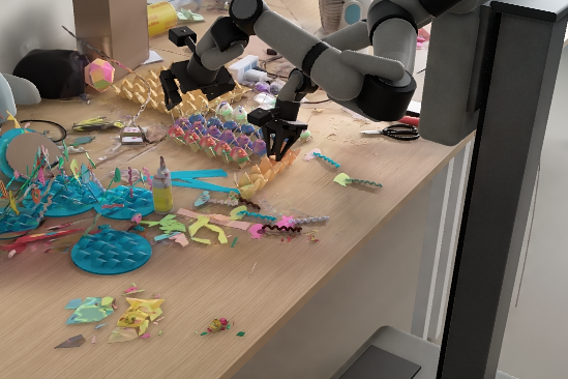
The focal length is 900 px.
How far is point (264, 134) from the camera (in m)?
2.09
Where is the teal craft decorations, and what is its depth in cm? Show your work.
Location: (138, 196)
Edge pixels: (115, 219), (119, 169)
Apparent size = √((119 − 115)² + (219 − 169)²) = 50 px
Actual size ≈ 11.2 cm
Depth = focal length × actual size ÷ apparent size = 900 × 11.2 ÷ 50 = 201.6 cm
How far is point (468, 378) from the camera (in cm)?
208.0
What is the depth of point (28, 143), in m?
2.11
